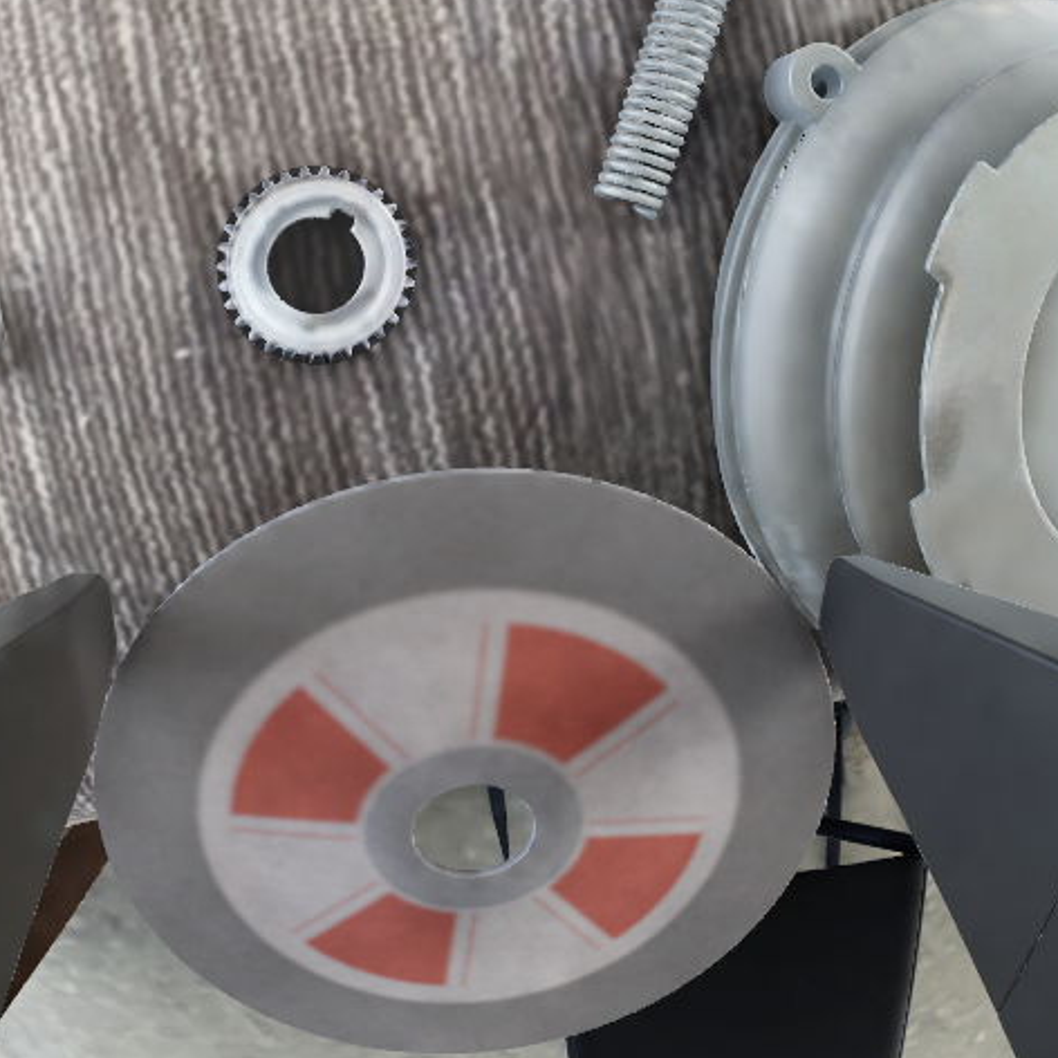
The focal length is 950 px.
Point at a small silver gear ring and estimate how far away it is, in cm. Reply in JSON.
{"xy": [326, 301], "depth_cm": 16.3}
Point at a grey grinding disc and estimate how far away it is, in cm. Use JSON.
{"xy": [386, 687], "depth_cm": 10.7}
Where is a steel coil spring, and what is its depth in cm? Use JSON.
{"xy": [678, 54], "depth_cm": 14.9}
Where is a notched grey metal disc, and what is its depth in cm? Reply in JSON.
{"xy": [1007, 256], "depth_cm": 12.4}
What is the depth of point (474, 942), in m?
0.118
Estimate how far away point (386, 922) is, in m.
0.117
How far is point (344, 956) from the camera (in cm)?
11.9
